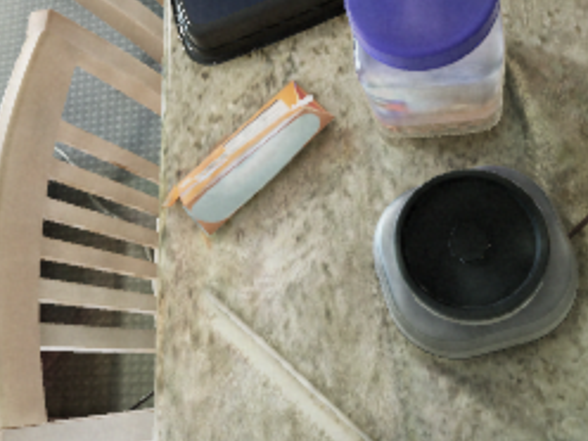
What is the true length of the orange snack package, not its size in pixels?
1: 16.4 cm 2: 11.4 cm

1

Distance, the wooden chair at x=15, y=437 to the orange snack package at x=247, y=174?
1: 15.1 cm 2: 32.3 cm

2

Give me the range from the camera to the wooden chair at x=15, y=437.
1: 58.8 cm 2: 195.4 cm 3: 107.2 cm

1

